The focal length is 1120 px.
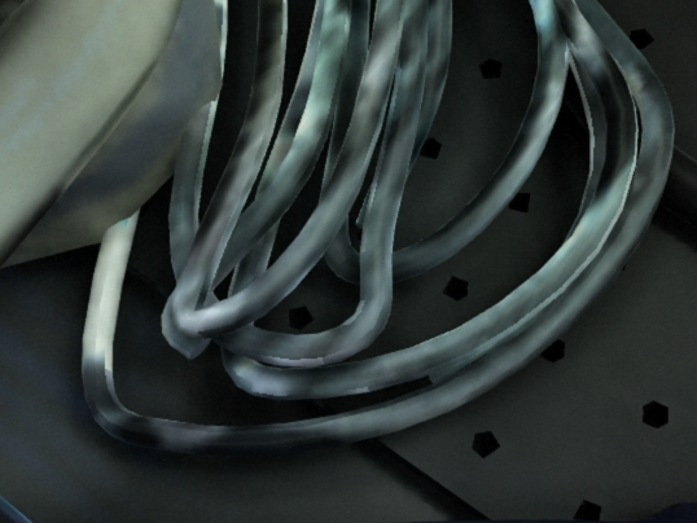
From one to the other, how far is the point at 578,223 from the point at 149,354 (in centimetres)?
10.7

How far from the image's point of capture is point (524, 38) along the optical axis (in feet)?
0.896

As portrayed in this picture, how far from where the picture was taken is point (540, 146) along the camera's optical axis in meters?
0.238

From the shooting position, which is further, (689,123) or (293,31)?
(293,31)

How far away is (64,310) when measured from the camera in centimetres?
27.9

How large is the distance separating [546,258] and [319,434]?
6.4 centimetres

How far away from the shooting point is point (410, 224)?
0.850ft

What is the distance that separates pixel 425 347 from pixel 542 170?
0.058 meters

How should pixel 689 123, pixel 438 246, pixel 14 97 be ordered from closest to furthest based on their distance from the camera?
pixel 14 97, pixel 438 246, pixel 689 123

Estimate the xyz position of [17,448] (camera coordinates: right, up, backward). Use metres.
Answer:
(-0.079, -0.044, -0.267)

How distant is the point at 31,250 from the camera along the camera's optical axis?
0.856 ft

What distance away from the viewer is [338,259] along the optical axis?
24.0 centimetres

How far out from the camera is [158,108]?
0.239 metres

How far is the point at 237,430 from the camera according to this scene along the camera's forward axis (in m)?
0.238

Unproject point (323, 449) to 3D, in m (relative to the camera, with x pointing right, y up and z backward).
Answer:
(-0.006, -0.043, -0.255)

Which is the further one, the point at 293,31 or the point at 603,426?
the point at 293,31

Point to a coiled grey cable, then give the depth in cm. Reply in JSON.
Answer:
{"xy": [610, 57], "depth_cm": 23.8}

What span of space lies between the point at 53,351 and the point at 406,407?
0.094m
